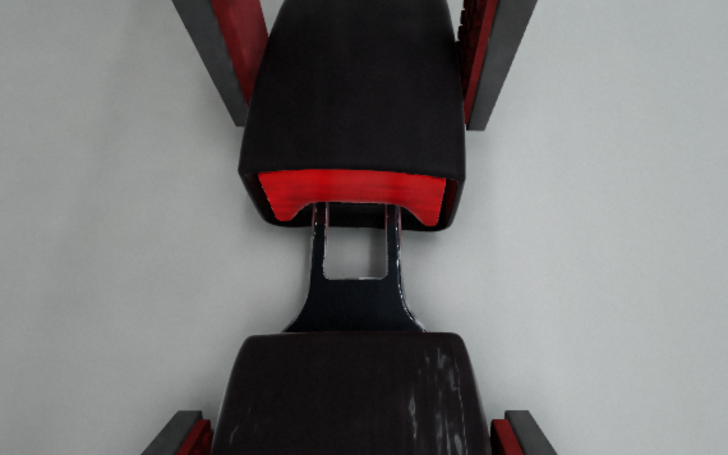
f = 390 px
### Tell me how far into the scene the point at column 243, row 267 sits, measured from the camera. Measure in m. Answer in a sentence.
Seen from the camera, the point at column 243, row 267 lies at a depth of 0.11 metres.

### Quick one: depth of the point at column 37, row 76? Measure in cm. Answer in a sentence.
The camera sees the point at column 37, row 76 at a depth of 14 centimetres.

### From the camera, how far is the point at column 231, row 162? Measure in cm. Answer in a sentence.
The distance between the lens and the point at column 231, row 162 is 12 centimetres.

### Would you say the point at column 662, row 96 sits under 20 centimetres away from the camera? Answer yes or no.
yes

